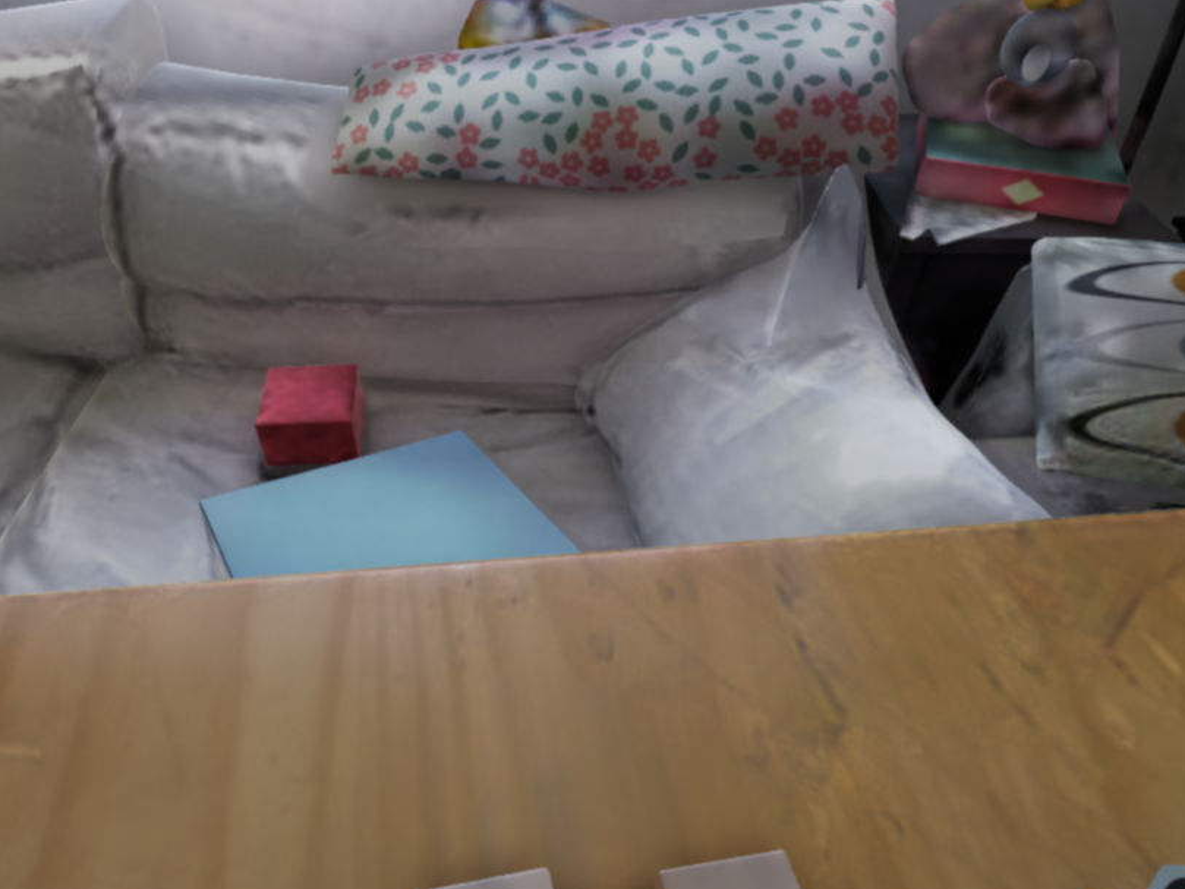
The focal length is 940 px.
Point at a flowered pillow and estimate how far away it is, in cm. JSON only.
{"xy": [759, 107], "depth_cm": 113.4}
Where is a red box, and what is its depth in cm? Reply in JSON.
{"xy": [295, 407], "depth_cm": 115.0}
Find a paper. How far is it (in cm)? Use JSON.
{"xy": [961, 216], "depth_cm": 128.4}
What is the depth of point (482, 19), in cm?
138.3
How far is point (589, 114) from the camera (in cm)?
116.9
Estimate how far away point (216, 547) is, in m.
0.93
